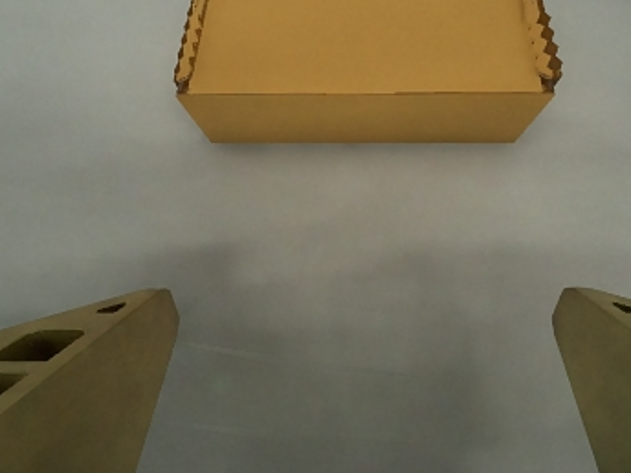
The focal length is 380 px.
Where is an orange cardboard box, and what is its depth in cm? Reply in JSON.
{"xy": [463, 39], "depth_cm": 15.1}
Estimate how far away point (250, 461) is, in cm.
13.4
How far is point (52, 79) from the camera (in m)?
0.203
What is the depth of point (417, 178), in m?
0.174
